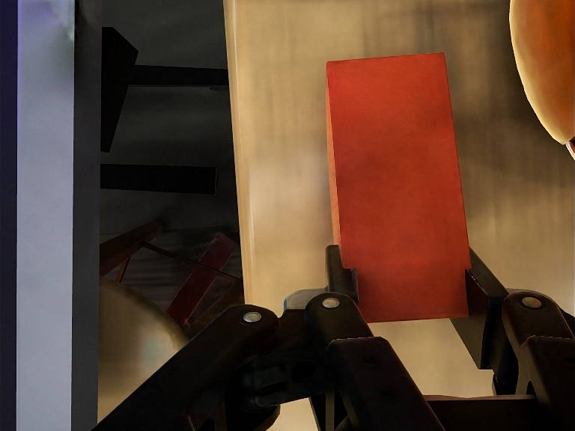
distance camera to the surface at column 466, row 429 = 3.3in
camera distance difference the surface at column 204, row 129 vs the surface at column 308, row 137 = 39.8in
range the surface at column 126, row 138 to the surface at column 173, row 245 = 10.7in
